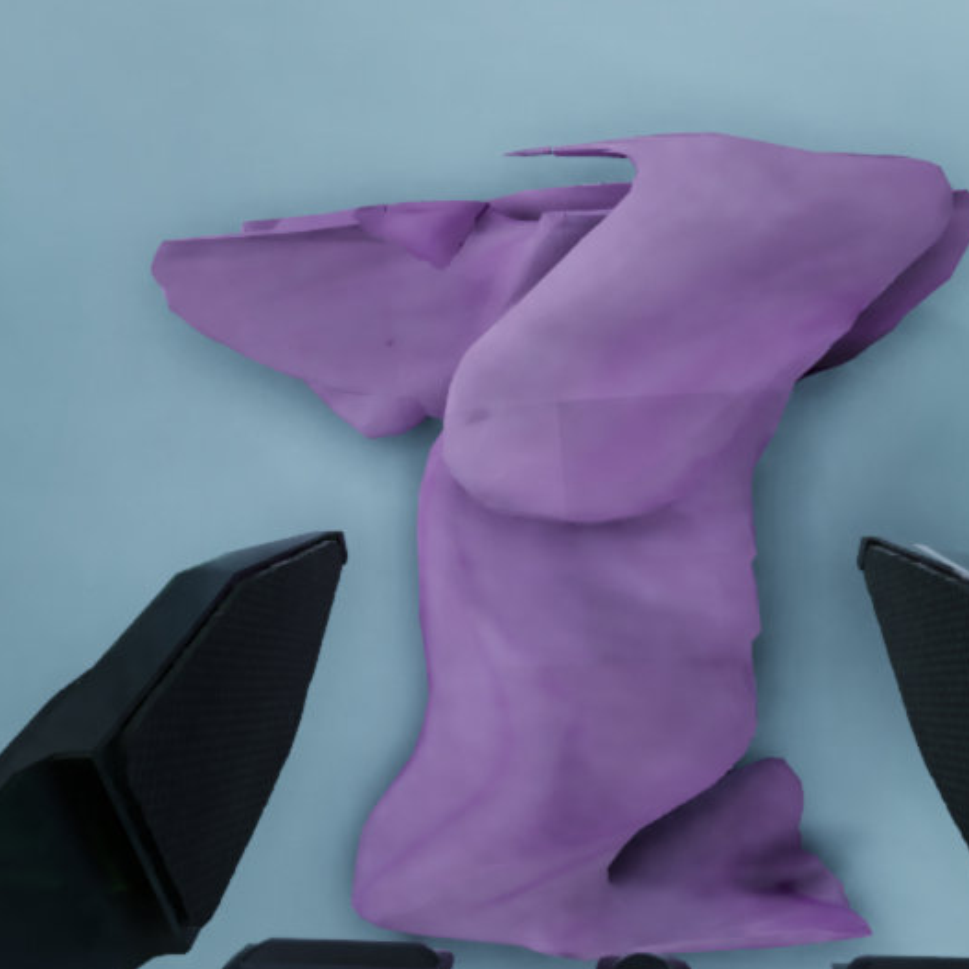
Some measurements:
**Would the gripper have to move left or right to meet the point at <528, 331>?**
Left.

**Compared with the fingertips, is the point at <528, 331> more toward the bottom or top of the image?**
Top.

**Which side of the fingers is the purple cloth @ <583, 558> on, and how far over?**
Left 4 mm.

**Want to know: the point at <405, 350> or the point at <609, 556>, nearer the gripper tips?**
The point at <609, 556>.

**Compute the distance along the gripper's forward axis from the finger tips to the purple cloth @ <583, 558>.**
9 mm.

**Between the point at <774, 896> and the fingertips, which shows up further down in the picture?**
The point at <774, 896>.

